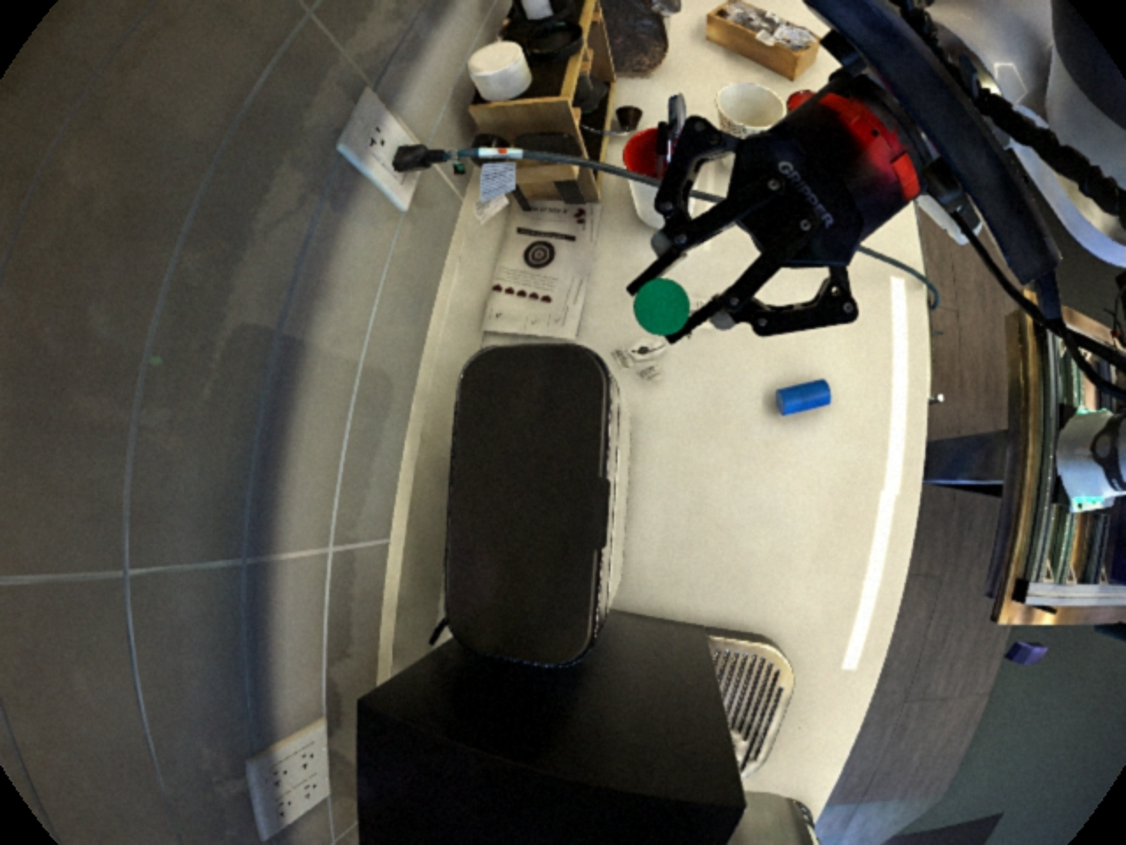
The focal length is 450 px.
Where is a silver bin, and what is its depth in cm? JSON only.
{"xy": [518, 523], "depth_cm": 31.8}
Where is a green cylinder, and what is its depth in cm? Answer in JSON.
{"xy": [653, 296], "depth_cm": 22.9}
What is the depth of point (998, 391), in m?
1.10
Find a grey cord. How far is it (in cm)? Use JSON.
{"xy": [416, 157], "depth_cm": 34.3}
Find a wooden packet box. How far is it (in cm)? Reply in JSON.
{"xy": [782, 66], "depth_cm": 51.3}
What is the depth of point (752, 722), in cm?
41.1
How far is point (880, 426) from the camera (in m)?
0.46
